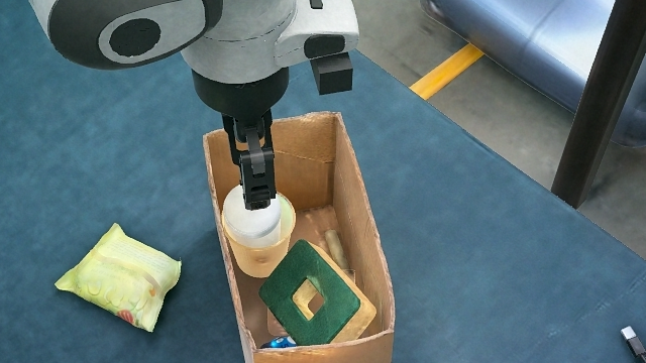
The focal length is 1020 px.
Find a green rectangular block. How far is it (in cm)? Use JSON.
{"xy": [310, 263], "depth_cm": 95.0}
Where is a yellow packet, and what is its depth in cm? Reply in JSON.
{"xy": [129, 283], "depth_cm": 101.5}
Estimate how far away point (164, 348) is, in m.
1.011
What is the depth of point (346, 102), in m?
1.186
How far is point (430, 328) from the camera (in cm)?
102.6
